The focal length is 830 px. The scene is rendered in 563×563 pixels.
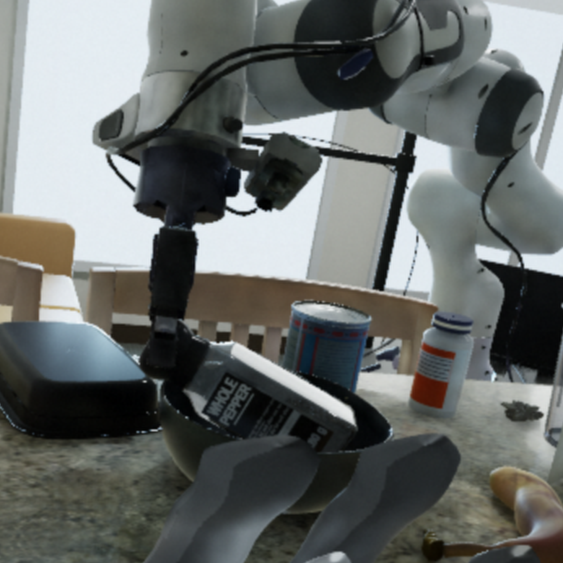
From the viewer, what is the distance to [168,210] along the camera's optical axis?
63.8 centimetres

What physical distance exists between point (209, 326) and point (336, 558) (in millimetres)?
872

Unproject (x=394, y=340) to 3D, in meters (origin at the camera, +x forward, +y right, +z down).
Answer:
(2.117, 0.274, 0.151)

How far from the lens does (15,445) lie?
644mm

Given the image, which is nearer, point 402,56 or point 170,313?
point 170,313

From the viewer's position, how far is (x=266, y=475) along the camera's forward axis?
0.228 m

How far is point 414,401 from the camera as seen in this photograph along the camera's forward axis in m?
0.902

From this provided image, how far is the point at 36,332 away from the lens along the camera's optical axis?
0.806 metres

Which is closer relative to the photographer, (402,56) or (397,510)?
(397,510)

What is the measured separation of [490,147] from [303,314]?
39.2 cm

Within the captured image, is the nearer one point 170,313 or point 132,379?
point 170,313

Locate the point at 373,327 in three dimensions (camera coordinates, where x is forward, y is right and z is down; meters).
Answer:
(1.137, 0.119, 0.064)

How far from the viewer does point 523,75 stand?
1023 millimetres

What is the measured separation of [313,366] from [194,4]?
1.079ft

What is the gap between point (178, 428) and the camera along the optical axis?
0.595 meters

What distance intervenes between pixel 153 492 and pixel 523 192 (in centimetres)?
83.3

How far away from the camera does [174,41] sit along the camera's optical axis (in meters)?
0.657
